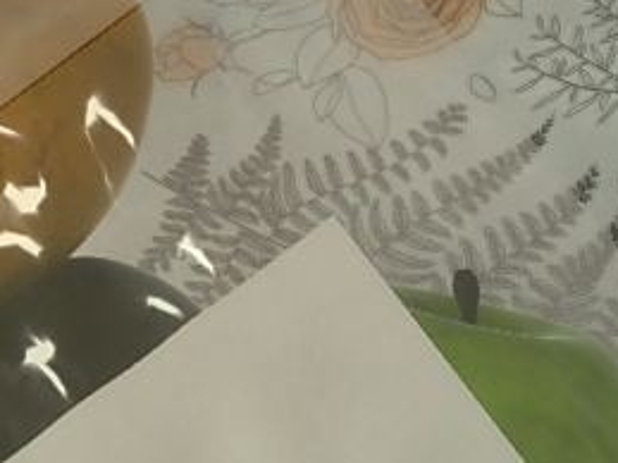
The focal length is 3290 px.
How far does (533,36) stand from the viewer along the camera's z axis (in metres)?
0.768

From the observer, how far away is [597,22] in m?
0.765

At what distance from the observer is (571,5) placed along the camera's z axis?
77.0 cm

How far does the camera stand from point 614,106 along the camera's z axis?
750mm

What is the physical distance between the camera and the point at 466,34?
2.542 ft

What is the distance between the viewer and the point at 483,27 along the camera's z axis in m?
0.774
